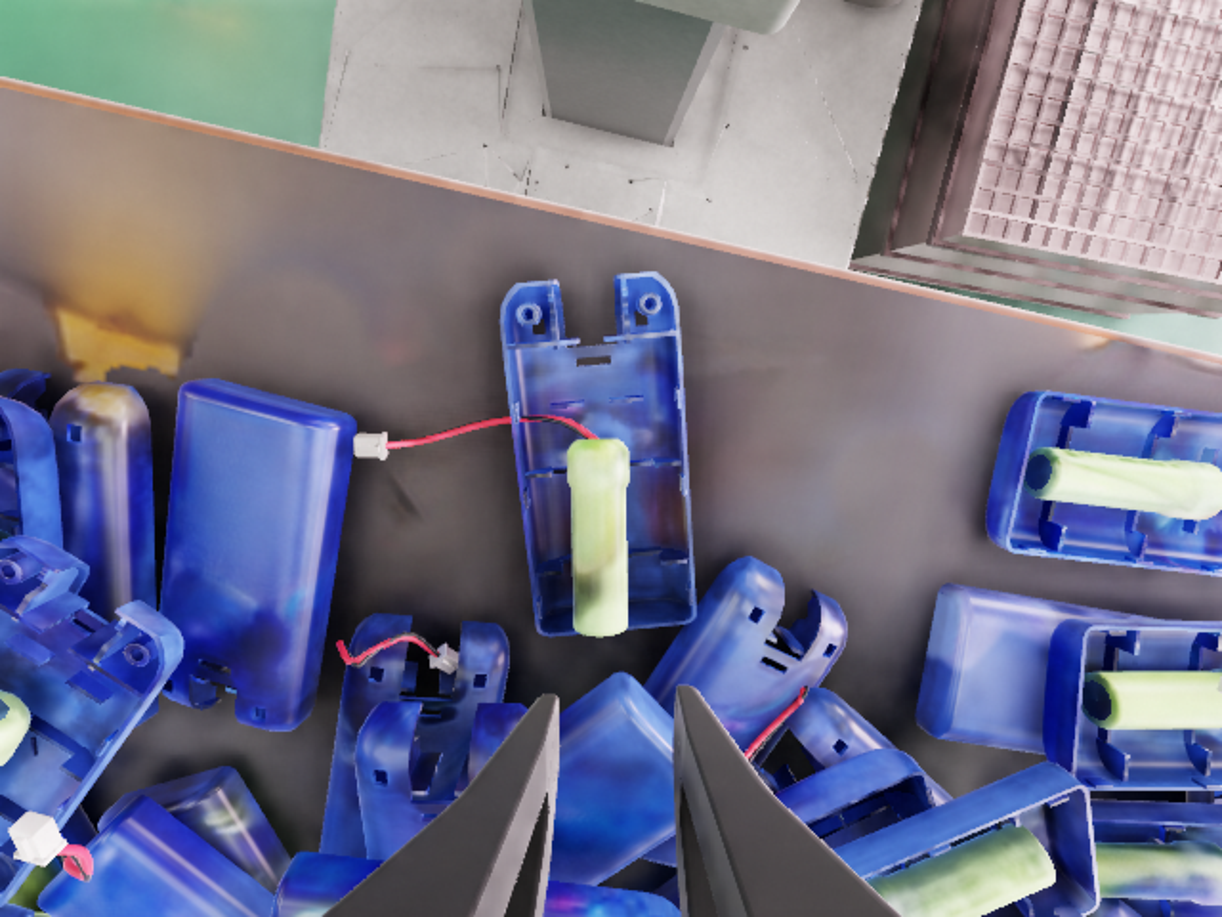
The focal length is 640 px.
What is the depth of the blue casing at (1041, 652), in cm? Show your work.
Physical size: about 4.2 cm
Endpoints: (1025, 750), (1051, 600)
Size in the image = sqrt((1051 - 1025)^2 + (750 - 600)^2) = 152 px
Distance = focal length * physical size / size in the image = 640 * 4.2 / 152 = 17.7 cm
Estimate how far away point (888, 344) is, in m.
0.168
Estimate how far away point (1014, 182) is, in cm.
56.6
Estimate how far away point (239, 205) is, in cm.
15.4
